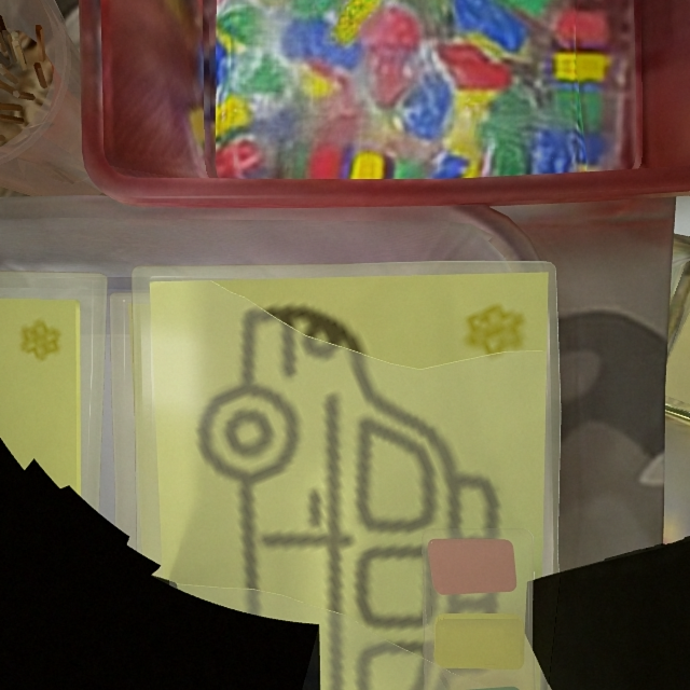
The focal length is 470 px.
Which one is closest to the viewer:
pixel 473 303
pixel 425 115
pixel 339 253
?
pixel 473 303

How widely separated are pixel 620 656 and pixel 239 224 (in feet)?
0.408

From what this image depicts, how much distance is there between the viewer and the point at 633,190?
0.404ft

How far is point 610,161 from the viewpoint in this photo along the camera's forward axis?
175 millimetres

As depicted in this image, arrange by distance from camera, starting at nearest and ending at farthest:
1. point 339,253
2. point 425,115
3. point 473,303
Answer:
point 473,303 < point 339,253 < point 425,115

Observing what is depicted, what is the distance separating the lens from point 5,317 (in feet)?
0.450

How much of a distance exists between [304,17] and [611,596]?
186 mm

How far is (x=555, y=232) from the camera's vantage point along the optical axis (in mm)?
176

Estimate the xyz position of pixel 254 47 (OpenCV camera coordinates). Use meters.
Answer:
(-0.031, -0.104, 0.163)

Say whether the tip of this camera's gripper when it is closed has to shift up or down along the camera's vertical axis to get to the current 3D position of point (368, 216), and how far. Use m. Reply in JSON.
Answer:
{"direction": "up", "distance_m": 0.086}

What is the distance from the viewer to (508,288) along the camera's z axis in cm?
9.9

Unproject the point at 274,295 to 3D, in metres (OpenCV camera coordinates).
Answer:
(-0.015, -0.010, 0.100)

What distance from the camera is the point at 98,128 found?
0.125 m

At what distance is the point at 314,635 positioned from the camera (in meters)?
0.016

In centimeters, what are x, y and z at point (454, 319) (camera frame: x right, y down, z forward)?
(2.3, -0.5, 9.9)

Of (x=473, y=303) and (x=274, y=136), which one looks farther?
(x=274, y=136)

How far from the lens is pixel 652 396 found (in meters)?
0.176

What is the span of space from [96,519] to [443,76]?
0.193m

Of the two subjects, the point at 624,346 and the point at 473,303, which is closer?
the point at 473,303

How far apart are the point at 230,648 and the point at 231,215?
0.127 metres

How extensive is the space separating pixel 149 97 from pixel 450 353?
123mm

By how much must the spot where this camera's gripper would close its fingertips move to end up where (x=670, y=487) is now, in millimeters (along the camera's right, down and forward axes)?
(272, 70, 290)

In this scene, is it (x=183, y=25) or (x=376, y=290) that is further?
(x=183, y=25)

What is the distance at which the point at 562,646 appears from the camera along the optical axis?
87 mm

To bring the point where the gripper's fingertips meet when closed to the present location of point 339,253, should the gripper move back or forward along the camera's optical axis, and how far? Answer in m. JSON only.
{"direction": "forward", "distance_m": 0.044}

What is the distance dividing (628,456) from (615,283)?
6.5 centimetres

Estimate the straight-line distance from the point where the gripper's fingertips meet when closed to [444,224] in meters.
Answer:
0.091
